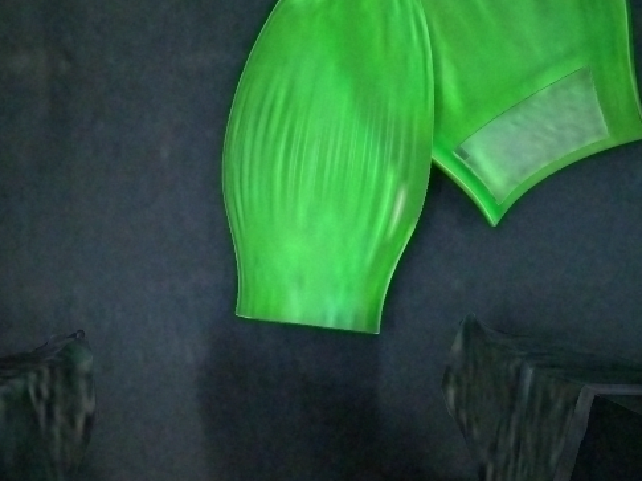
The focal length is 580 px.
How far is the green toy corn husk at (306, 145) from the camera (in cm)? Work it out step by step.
Physical size ≈ 3.4 cm
Edges: (225, 136), (431, 161)
Size in pixels = √((431 - 225)² + (161 - 136)²) = 208 px
Distance from the camera = focal length · physical size / size in pixels = 580 · 3.4 / 208 = 9.5 cm
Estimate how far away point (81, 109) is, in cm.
10.2
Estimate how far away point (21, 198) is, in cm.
10.6
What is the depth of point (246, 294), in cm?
10.0
